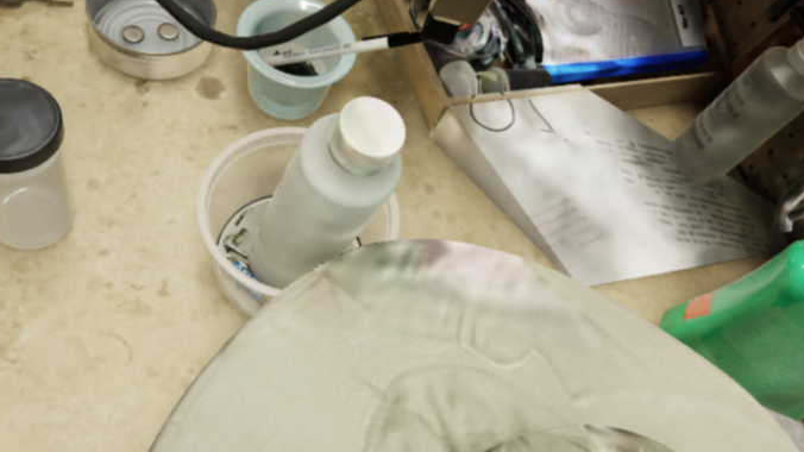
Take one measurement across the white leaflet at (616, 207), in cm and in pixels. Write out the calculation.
Actual size ≈ 25.0 cm
Opposite edges: (452, 106), (710, 265)
Apparent size = √((710 − 452)² + (265 − 106)²) = 303 px
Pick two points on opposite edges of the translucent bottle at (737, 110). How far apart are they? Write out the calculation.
Actual size ≈ 4.9 cm
Opposite edges: (722, 92), (765, 141)
Apparent size = √((765 − 722)² + (141 − 92)²) = 65 px
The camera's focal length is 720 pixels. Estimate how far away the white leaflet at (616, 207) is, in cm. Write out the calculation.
Depth = focal length × actual size / apparent size = 720 × 25.0 / 303 = 59.4 cm
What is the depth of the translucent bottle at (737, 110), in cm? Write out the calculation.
Depth = focal length × actual size / apparent size = 720 × 4.9 / 65 = 54.3 cm
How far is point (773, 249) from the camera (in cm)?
62.0
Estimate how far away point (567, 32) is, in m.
0.624
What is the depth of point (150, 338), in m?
0.425
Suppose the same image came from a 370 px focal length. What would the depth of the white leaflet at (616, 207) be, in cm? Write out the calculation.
Depth = focal length × actual size / apparent size = 370 × 25.0 / 303 = 30.5 cm
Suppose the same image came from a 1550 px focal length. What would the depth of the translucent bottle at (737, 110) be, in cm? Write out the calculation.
Depth = focal length × actual size / apparent size = 1550 × 4.9 / 65 = 116.8 cm
